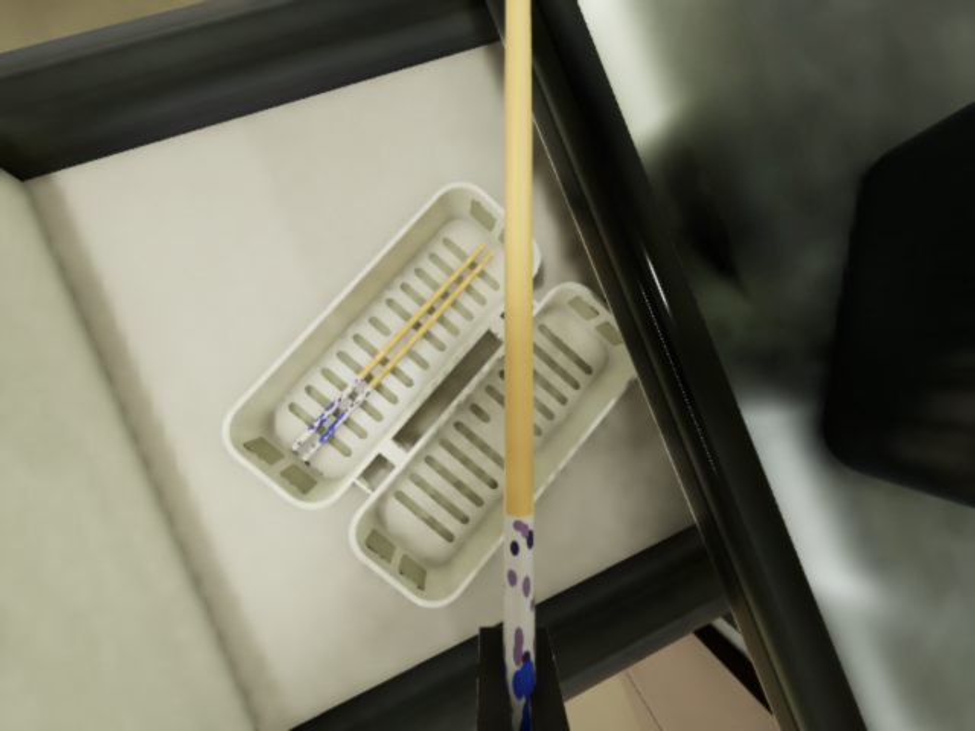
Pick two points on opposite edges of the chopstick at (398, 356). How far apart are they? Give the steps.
Real span ≈ 23.3 cm
Edges: (303, 461), (493, 252)
Apparent span = √((493 - 303)² + (461 - 252)²) = 282 px
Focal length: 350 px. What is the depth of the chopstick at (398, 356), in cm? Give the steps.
Depth = focal length × real span / apparent span = 350 × 23.3 / 282 = 28.9 cm
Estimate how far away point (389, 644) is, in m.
0.298
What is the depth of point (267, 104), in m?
0.296
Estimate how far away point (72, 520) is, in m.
0.220
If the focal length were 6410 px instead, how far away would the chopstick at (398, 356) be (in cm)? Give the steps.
Depth = focal length × real span / apparent span = 6410 × 23.3 / 282 = 529.6 cm
